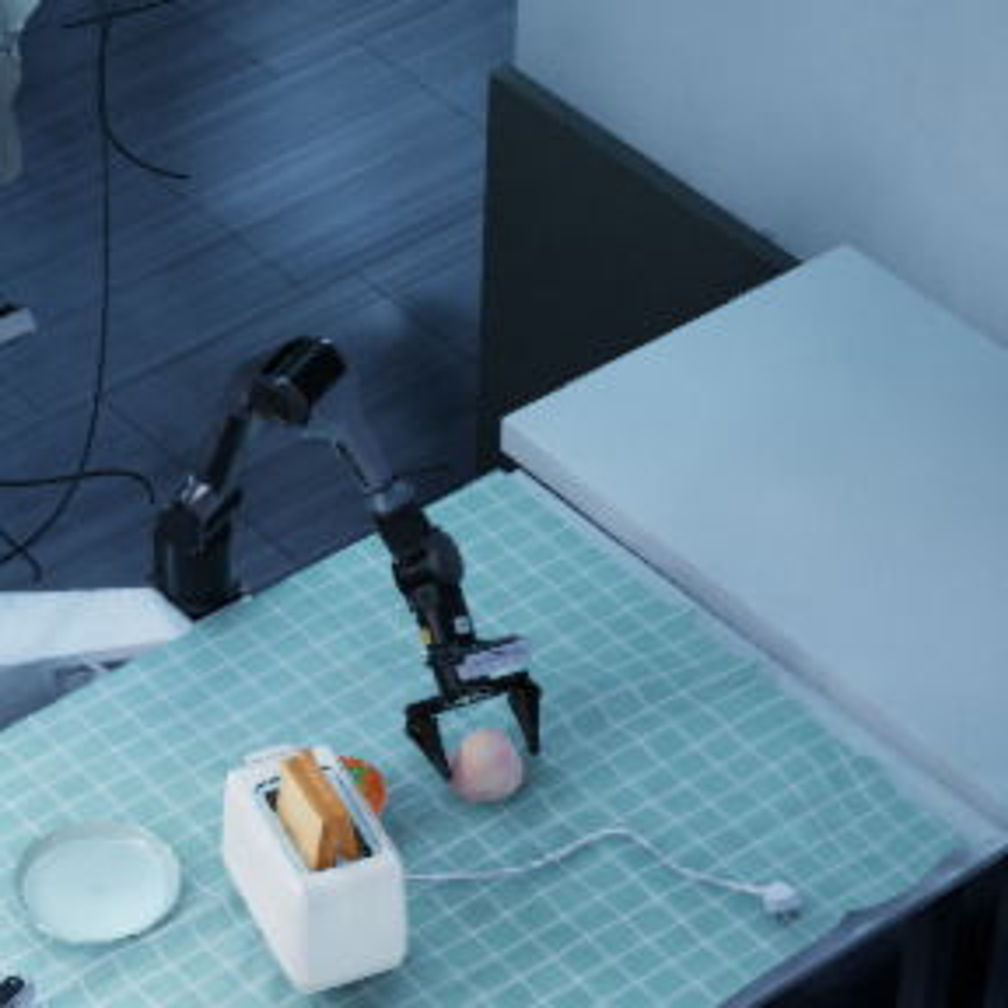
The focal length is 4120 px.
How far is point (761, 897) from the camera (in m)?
4.380
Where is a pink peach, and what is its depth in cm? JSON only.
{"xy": [481, 757], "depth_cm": 446.4}
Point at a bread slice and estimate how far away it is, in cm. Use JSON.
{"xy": [320, 838], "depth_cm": 419.0}
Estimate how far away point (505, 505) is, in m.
4.882
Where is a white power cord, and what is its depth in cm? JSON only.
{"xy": [775, 894], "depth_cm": 433.5}
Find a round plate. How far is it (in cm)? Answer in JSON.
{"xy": [124, 862], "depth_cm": 443.8}
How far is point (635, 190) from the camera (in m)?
5.461
